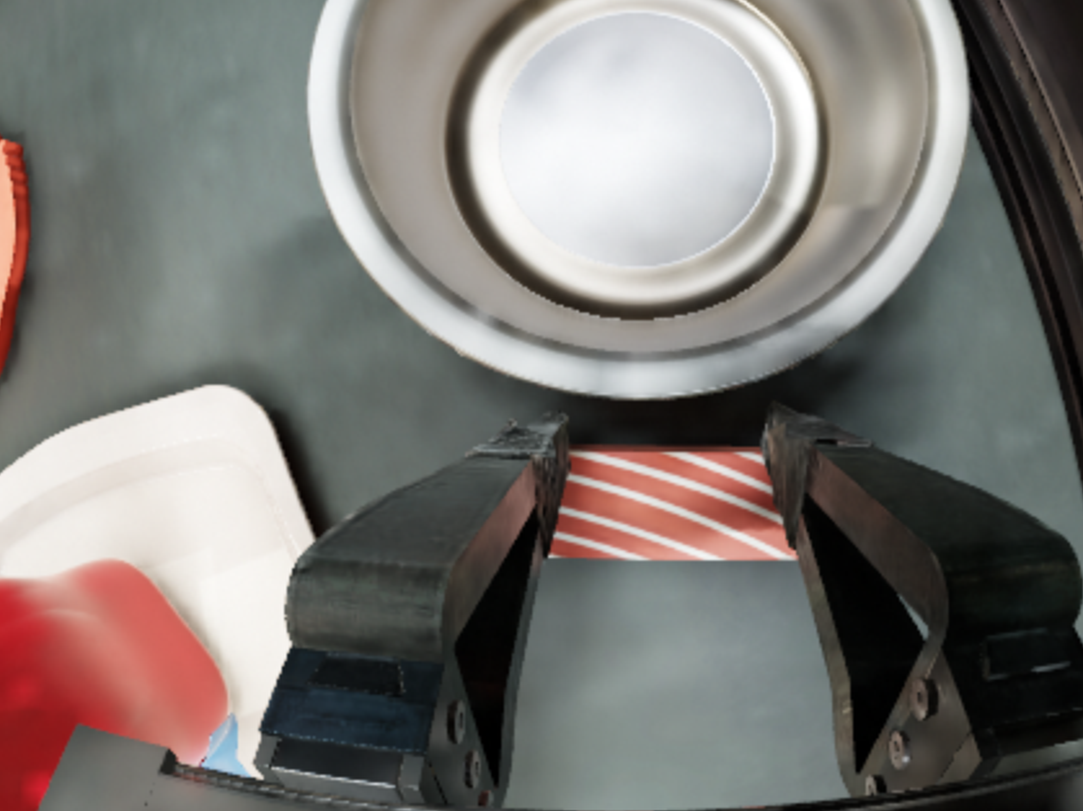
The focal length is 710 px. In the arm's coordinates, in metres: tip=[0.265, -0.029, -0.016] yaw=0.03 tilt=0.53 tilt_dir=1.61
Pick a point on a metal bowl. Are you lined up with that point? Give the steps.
Metal bowl: at (693, 78)
Going straight down, the gripper lands at: (661, 409)
Gap right in the picture ≈ 0.008 m
Gap up in the picture ≈ 0.081 m
Picture right, in the arm's axes = (cos(yaw), sin(yaw)) = (cos(0.03), sin(0.03)) = (1.000, 0.030)
Picture up, in the arm's axes = (-sin(yaw), cos(yaw)) = (-0.030, 1.000)
Move = gap right × picture right + gap up × picture up = 0.008 × (1.000, 0.030) + 0.081 × (-0.030, 1.000) = (0.006, 0.081) m
New position = tip + move = (0.265, -0.029) + (0.006, 0.081) = (0.271, 0.052) m
Length of the move = √(0.006² + 0.081²) = 0.081 m
Lined up (within 0.02 m)? 0.081 ≥ 0.02, so no
